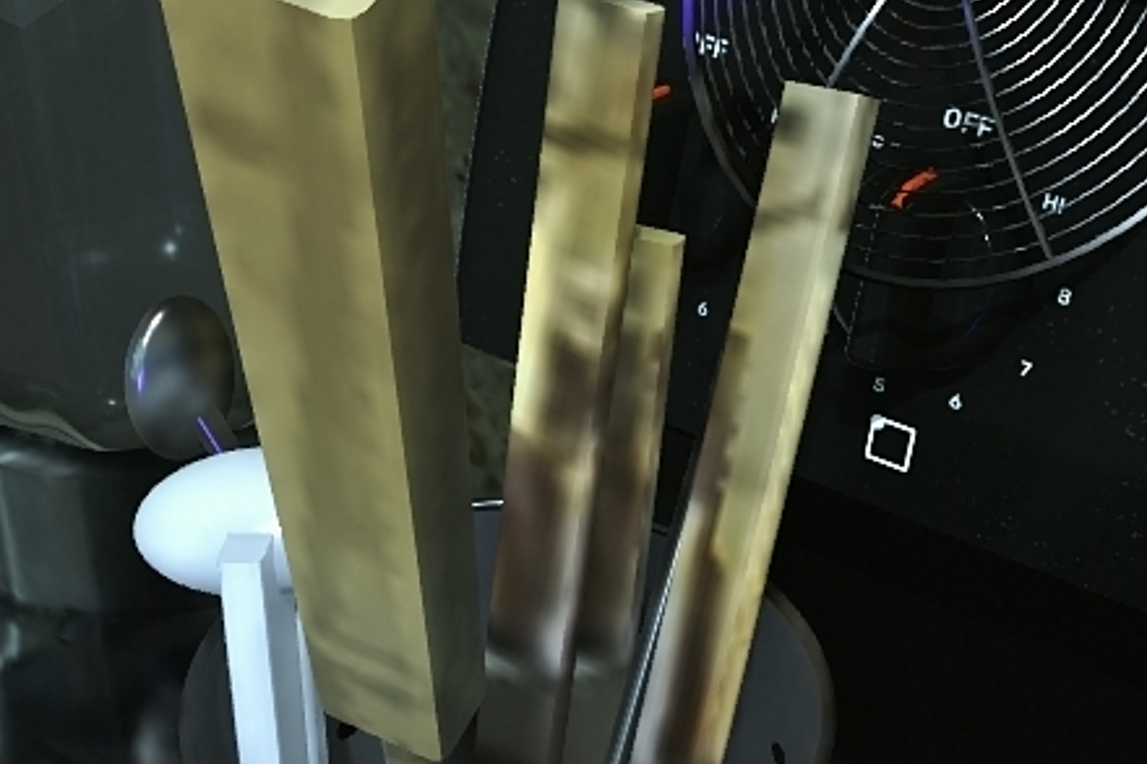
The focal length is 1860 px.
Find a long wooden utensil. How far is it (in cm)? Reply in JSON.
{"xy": [387, 601], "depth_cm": 21.9}
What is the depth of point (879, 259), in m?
0.421
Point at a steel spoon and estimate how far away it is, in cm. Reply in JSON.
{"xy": [183, 410], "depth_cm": 35.5}
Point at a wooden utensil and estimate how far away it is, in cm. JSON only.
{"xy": [543, 504], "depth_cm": 38.1}
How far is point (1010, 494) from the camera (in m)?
0.454
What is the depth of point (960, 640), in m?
0.528
